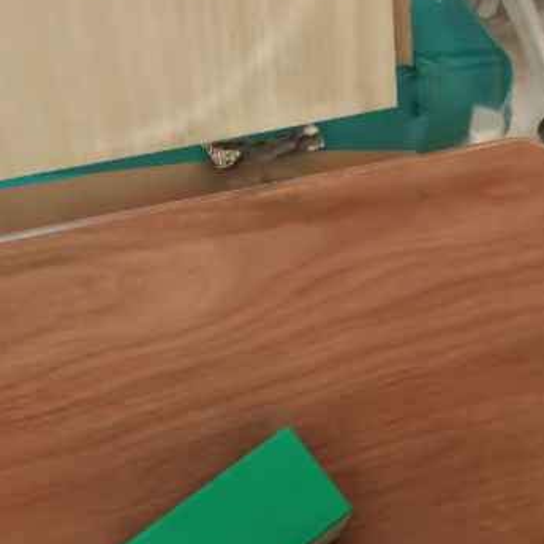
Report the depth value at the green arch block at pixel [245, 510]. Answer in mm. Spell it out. One hundred ninety-three millimetres.
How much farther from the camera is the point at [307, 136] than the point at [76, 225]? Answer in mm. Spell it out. Forty-eight millimetres.
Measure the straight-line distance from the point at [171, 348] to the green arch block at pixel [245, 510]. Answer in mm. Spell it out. Seventy-two millimetres.
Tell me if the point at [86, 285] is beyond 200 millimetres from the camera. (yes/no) Yes.
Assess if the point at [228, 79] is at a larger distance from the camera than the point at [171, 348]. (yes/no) Yes.
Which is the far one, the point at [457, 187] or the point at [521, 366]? The point at [457, 187].
